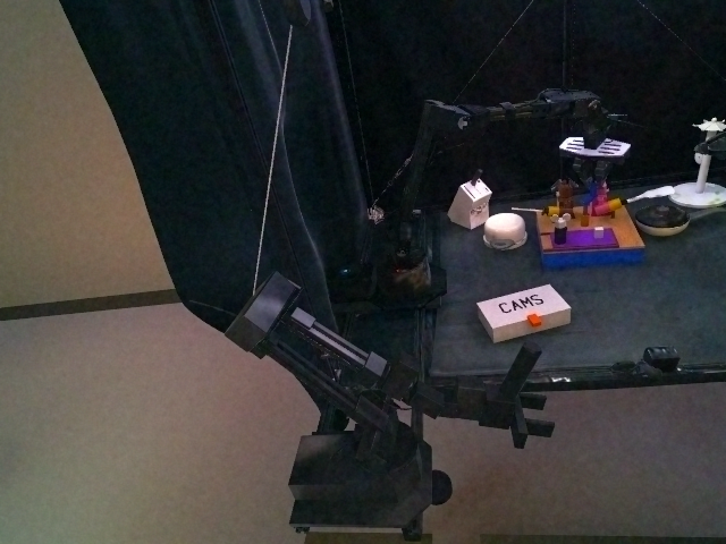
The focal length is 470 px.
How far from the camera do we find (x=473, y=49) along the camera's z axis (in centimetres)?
126.4

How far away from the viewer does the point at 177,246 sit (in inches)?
24.61

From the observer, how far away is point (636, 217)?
1192mm

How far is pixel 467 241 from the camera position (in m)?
1.330

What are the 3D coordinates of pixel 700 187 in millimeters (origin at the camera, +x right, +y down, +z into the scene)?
(903, -226, 1258)

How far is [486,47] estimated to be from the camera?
125.7 centimetres

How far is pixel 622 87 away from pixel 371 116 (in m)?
0.688

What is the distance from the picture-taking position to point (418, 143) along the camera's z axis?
1.003 metres

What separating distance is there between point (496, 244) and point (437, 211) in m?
0.316

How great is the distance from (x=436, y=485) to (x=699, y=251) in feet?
2.782

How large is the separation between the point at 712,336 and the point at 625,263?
0.271m

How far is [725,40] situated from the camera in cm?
118.4

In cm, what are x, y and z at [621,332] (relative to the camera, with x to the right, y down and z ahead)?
(50.8, 11.9, 92.5)

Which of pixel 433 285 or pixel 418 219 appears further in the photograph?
pixel 418 219

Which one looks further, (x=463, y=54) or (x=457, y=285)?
(x=463, y=54)

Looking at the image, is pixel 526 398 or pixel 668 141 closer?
pixel 526 398

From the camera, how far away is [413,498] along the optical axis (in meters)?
0.700

